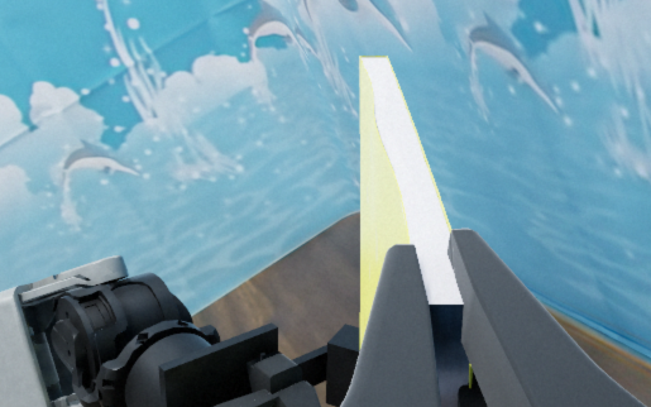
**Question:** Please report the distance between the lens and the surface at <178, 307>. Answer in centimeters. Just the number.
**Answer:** 47.9

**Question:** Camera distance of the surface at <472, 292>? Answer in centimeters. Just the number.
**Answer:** 7.9

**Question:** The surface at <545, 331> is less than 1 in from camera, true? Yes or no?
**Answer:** no

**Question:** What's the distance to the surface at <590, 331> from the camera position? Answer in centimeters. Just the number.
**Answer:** 46.6

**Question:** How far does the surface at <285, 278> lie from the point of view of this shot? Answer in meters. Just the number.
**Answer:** 0.773

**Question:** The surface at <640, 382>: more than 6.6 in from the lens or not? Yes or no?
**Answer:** yes

